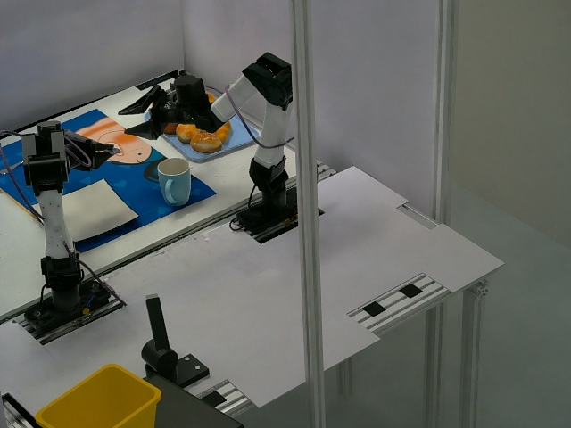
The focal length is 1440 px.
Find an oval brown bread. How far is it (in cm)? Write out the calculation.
Location: (199, 144)
Endpoints: (190, 143), (221, 143)
Size in the image = 221 - 190 = 31 px
Actual size: about 8.5 cm
Depth = focal length * actual size / size in the image = 1440 * 8.5 / 31 = 394.8 cm
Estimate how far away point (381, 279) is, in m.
3.417
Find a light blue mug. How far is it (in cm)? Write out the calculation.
Location: (180, 176)
Endpoints: (174, 158), (174, 205)
Size in the image = 205 - 158 = 47 px
Actual size: about 12.4 cm
Depth = focal length * actual size / size in the image = 1440 * 12.4 / 47 = 379.9 cm
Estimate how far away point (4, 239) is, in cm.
362.2
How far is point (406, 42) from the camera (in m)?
3.486
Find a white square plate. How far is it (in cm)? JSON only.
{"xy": [108, 214], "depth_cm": 367.7}
